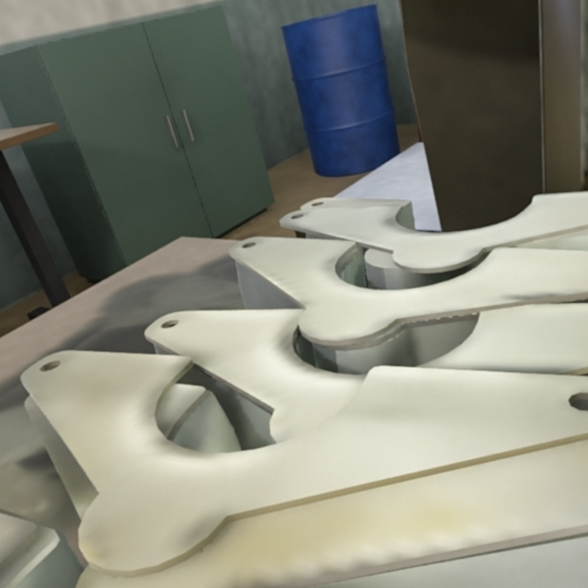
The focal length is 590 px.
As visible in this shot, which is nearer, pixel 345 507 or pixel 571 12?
pixel 345 507

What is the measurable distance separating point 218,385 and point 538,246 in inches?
5.45

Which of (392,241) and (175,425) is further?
(392,241)

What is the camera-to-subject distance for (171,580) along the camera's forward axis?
12.2 cm

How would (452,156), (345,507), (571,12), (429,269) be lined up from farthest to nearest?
1. (452,156)
2. (571,12)
3. (429,269)
4. (345,507)

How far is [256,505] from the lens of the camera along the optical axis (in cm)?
13.3

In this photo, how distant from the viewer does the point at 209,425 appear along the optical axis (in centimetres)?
18.6

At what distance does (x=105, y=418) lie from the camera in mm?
182

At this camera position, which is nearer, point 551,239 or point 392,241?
point 551,239

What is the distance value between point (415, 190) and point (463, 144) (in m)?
1.011

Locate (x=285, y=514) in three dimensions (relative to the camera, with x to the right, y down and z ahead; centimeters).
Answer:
(-0.2, 4.9, 13.1)

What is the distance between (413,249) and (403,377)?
0.315 feet

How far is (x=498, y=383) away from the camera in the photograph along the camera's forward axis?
0.503 feet

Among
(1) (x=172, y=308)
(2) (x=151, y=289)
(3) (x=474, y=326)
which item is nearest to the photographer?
(3) (x=474, y=326)

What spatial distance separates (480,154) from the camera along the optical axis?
18.69 inches

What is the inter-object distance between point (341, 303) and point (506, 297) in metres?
0.060

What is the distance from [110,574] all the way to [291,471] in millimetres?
44

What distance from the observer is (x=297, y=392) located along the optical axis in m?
0.177

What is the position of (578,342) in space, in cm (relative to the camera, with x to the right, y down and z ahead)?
(8.2, 1.4, 16.6)

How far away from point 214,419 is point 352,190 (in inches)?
57.16

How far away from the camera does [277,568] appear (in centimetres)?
11.8

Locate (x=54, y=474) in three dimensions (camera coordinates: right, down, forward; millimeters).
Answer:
(-108, 82, 274)

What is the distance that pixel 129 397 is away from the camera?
0.622 ft
